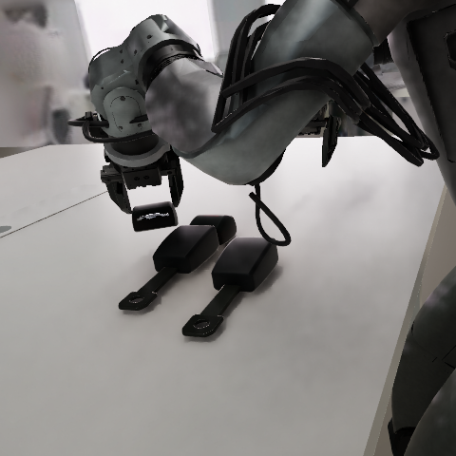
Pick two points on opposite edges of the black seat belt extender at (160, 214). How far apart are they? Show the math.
Actual span ≈ 5.0 cm
Endpoints: (132, 219), (176, 212)
Span in the image = √((176 − 132)² + (219 − 212)²) = 45 px
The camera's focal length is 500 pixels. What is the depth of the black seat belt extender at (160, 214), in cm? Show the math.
Depth = focal length × actual span / span in the image = 500 × 5.0 / 45 = 55.6 cm
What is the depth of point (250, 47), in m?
0.335
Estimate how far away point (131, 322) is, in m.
0.463
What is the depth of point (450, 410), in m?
0.450
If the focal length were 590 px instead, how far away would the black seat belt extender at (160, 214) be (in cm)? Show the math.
Depth = focal length × actual span / span in the image = 590 × 5.0 / 45 = 65.6 cm
